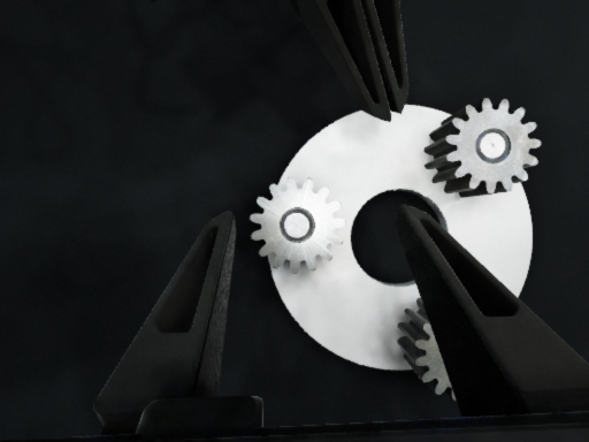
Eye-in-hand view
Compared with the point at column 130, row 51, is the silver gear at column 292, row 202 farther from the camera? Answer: Nope
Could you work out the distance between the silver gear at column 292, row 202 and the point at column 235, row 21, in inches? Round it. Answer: Estimated: 4 in.
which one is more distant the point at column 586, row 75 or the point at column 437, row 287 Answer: The farther one is the point at column 586, row 75.
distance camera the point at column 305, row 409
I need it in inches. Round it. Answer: The point at column 305, row 409 sits about 7 in away.
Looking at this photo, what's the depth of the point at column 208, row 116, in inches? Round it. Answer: Looks like 7 in.
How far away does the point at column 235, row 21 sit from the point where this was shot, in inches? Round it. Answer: Looks like 7 in.
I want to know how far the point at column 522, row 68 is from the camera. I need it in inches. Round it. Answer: Somewhere near 7 in.
